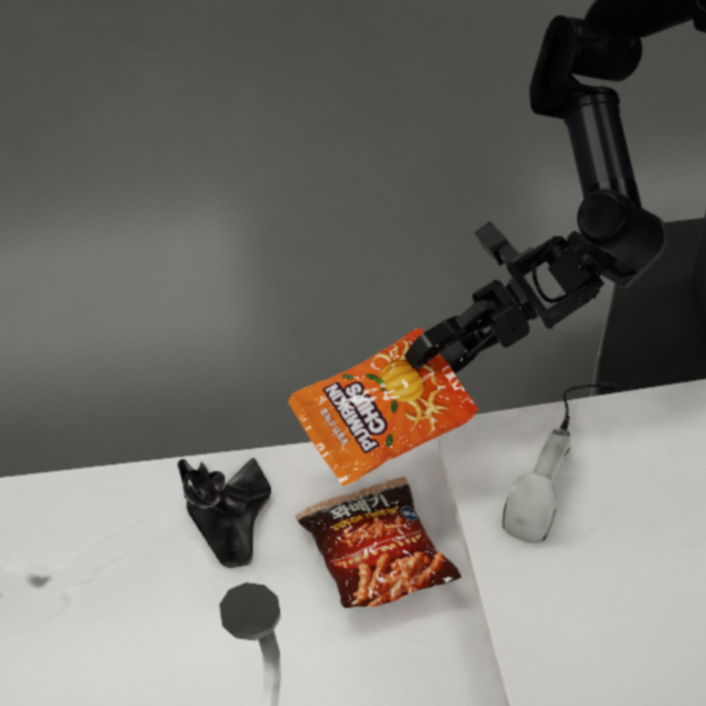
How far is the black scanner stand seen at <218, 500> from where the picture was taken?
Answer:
~331cm
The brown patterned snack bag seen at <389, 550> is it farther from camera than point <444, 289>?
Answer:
No
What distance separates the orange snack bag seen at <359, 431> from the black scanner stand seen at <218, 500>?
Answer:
~21cm
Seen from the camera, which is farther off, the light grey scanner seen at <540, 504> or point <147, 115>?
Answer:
Point <147, 115>
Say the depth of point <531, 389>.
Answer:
~448cm
